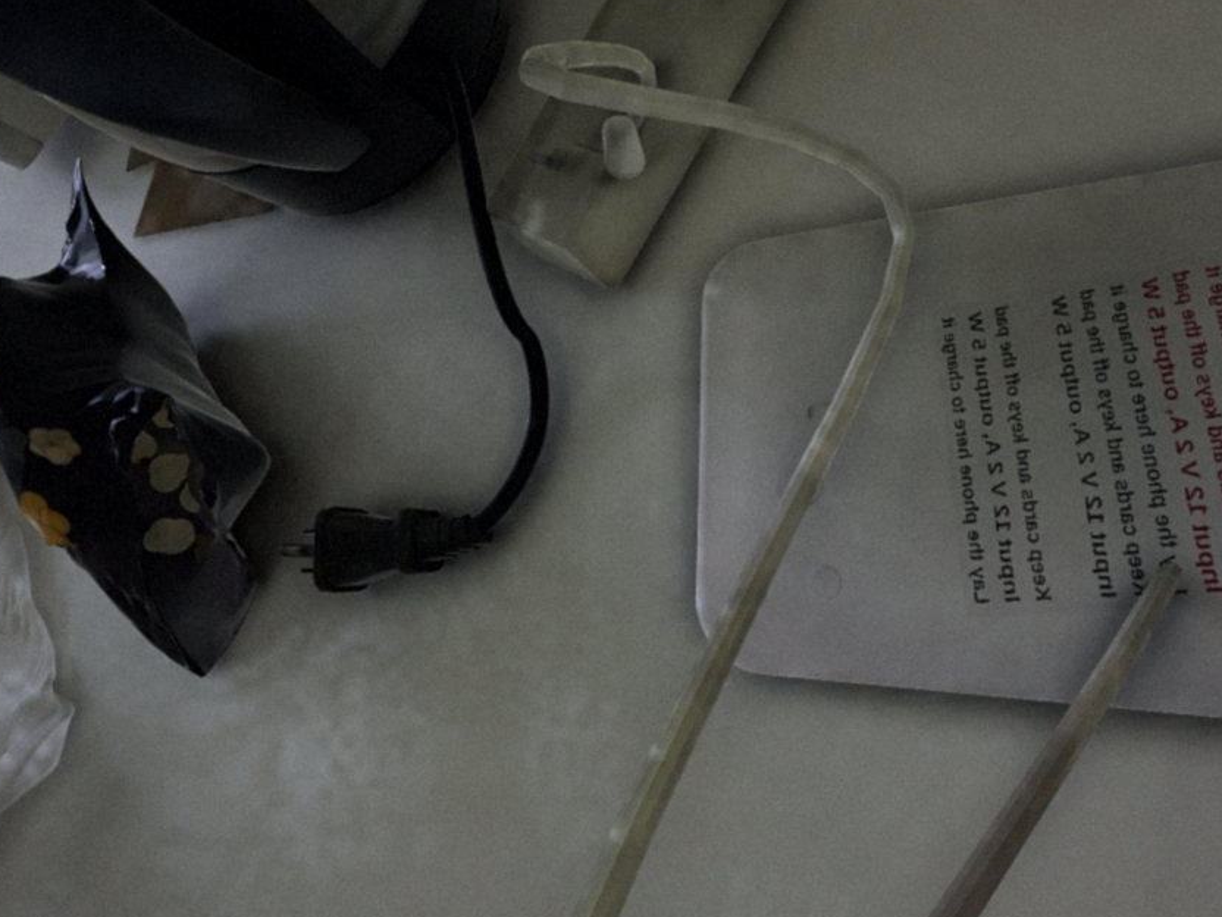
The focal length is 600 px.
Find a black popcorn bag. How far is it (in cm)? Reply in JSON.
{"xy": [66, 422], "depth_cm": 17.4}
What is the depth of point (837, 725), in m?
0.142
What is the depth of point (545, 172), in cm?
17.3
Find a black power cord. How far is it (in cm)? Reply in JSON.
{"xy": [417, 550], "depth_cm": 18.1}
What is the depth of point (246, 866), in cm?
19.4
